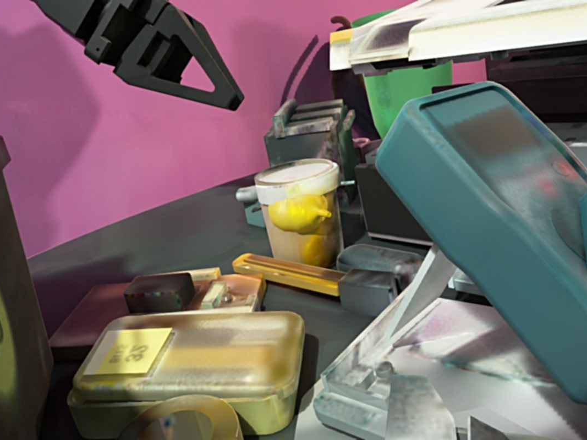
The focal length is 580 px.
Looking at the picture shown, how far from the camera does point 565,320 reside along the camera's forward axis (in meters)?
0.17

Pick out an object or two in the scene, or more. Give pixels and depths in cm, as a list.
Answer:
- teal multimeter (445, 145): 19.0 cm
- yellow utility knife (376, 292): 31.3 cm

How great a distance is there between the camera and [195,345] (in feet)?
0.92

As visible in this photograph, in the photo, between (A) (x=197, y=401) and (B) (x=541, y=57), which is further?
(B) (x=541, y=57)

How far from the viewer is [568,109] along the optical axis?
36.7 cm

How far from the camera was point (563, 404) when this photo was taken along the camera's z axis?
211 mm

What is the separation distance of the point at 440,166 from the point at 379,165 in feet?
0.09

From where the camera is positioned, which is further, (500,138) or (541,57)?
(541,57)

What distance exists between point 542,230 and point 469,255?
23 millimetres

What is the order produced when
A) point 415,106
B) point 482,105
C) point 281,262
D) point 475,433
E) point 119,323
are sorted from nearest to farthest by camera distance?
point 475,433 < point 415,106 < point 482,105 < point 119,323 < point 281,262

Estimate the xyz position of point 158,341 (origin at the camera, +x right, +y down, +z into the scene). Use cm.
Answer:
(-6.6, 5.9, 28.1)

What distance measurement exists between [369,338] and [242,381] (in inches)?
2.47

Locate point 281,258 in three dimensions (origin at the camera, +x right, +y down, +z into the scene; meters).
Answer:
(-0.008, 0.025, 0.380)

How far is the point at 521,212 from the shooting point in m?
0.18

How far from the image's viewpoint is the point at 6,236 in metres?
0.28

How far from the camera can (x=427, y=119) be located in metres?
0.20

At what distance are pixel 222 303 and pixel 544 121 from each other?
24.3 cm

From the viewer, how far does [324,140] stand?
1.472ft
